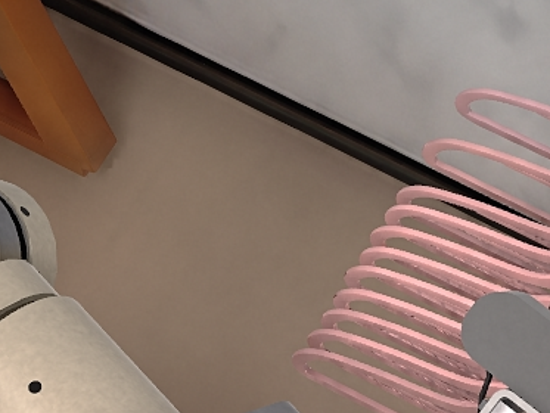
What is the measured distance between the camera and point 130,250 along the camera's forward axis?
3478mm

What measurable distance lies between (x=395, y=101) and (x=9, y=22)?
1.223 feet

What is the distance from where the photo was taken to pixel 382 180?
3.491 metres

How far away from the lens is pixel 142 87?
3.558 m

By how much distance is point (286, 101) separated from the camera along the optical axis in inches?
137.12

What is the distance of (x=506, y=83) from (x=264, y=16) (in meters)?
0.282

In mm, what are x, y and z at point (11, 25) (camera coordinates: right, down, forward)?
(-243, -167, 3288)

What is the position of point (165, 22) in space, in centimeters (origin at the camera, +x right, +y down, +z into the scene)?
(-10.7, -18.0, 349.8)

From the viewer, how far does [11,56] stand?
3351 mm

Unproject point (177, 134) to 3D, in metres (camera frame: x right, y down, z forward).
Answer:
(-0.096, -0.071, 3.531)

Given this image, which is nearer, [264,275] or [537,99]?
[537,99]

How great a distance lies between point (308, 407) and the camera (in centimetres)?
338.8

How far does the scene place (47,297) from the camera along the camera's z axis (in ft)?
7.159

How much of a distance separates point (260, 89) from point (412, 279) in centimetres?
87.8

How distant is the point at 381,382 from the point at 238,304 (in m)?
0.842

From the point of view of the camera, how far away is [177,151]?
11.558 ft

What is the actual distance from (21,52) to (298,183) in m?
0.333

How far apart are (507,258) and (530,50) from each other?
45.3 cm

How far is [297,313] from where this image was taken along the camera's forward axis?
3.433 metres

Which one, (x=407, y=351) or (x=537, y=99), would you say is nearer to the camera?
(x=537, y=99)
